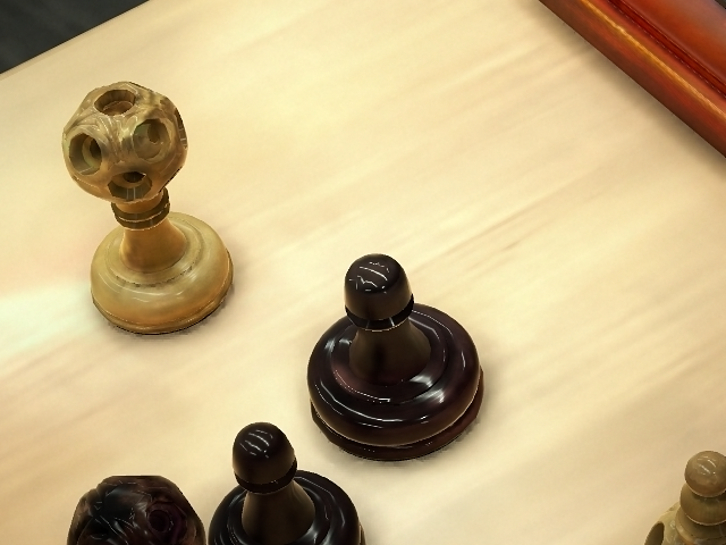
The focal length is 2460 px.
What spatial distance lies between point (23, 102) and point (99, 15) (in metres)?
1.606

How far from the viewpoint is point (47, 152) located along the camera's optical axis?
582 mm

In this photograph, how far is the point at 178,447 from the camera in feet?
1.683

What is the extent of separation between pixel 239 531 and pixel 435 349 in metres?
0.058

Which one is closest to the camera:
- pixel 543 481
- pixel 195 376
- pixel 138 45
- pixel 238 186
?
pixel 543 481

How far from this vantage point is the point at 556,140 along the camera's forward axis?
0.562 m

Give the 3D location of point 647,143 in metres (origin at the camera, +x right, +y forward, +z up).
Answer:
(0.064, 0.558, 0.029)

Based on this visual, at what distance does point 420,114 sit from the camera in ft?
1.884

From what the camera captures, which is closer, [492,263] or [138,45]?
[492,263]

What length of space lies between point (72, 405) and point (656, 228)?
13.3cm

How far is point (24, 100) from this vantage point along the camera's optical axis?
596 mm

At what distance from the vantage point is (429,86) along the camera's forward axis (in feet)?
1.904

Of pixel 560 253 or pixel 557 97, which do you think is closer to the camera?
pixel 560 253

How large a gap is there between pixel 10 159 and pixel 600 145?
0.456 feet

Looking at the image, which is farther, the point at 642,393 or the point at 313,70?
the point at 313,70

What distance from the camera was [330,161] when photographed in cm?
56.7

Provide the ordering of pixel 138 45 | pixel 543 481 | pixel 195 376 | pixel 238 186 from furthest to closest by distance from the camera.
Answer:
pixel 138 45, pixel 238 186, pixel 195 376, pixel 543 481

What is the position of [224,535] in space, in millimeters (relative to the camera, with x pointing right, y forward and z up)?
(-27, 481, -51)

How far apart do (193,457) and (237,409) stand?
1.5 centimetres

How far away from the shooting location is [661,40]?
0.560 meters

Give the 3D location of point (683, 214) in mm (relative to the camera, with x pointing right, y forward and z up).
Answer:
(70, 541, 13)

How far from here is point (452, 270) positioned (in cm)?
53.8

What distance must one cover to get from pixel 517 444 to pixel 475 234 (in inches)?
2.42
